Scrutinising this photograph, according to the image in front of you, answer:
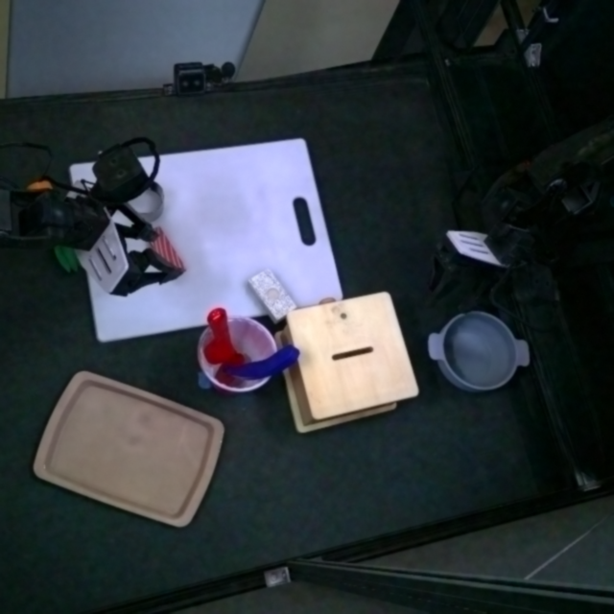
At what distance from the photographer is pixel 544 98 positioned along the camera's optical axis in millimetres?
1293

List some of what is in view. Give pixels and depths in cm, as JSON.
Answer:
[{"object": "grey blue pot", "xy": [483, 361], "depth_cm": 113.5}, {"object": "pinkish beige tray", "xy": [153, 446], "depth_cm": 100.8}, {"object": "white sushi rice block", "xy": [274, 301], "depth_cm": 107.4}, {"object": "blue utensil", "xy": [266, 367], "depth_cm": 94.7}, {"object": "wooden box", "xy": [342, 345], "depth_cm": 98.6}]

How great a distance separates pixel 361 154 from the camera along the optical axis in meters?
1.208

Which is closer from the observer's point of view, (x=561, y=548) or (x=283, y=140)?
(x=561, y=548)

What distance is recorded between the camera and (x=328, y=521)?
1023mm

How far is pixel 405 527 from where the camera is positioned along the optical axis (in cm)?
104.0

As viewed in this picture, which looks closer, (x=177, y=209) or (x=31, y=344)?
(x=31, y=344)

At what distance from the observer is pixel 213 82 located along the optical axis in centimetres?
121.1

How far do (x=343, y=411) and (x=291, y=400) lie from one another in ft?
0.384

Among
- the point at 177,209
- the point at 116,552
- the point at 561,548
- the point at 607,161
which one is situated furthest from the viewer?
the point at 177,209

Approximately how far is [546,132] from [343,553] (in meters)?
0.780

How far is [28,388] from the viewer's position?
100.5 centimetres

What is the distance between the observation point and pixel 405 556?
0.902 meters

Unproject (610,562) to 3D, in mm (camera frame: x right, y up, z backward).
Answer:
(204, -171, -500)

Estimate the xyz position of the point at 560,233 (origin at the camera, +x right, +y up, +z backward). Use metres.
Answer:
(0.375, 0.108, -1.103)

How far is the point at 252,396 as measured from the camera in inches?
41.60

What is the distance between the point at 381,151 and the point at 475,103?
8.01 inches

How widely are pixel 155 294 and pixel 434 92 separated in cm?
59.0
